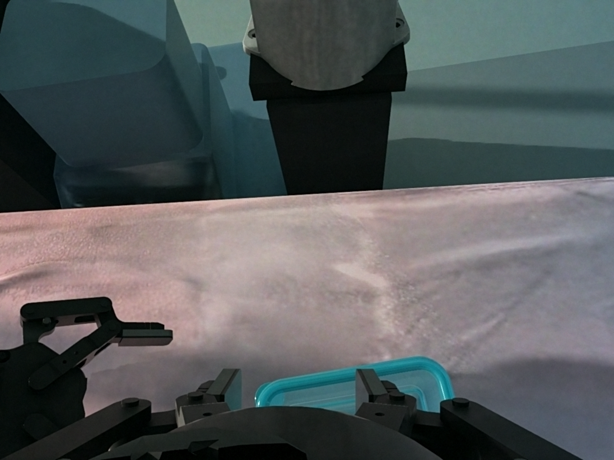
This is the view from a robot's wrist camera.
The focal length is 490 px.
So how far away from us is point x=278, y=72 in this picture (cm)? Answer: 53.5cm.
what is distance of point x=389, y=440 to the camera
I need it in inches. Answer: 2.5in.
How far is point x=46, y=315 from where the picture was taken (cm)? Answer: 34.1cm.
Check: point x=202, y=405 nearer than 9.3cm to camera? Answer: No.
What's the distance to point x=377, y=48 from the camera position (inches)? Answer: 20.3in.
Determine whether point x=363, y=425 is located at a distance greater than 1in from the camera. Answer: Yes.
